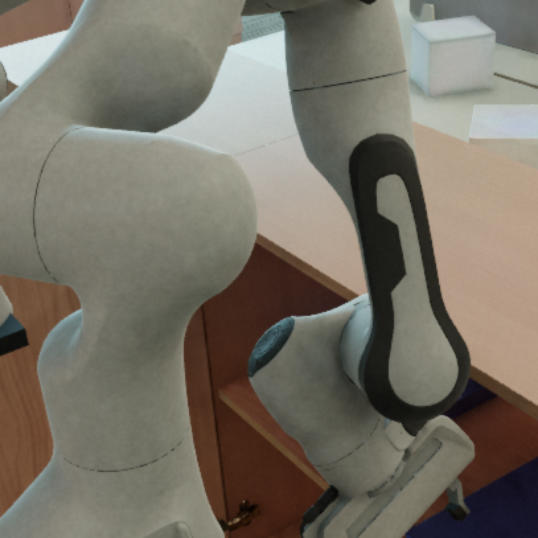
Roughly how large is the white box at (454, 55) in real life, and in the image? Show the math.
True size: about 18.4 cm
Opposite edges: (411, 62), (494, 50)
Apparent size = sqrt((494 - 411)^2 + (62 - 50)^2) = 84 px
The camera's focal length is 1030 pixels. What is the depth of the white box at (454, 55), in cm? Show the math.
Distance from the camera = focal length * true size / apparent size = 1030 * 18.4 / 84 = 225.6 cm
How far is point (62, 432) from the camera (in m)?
0.772
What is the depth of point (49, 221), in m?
0.662
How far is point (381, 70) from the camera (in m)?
0.910
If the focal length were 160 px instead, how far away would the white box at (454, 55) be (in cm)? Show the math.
Distance from the camera = focal length * true size / apparent size = 160 * 18.4 / 84 = 35.0 cm
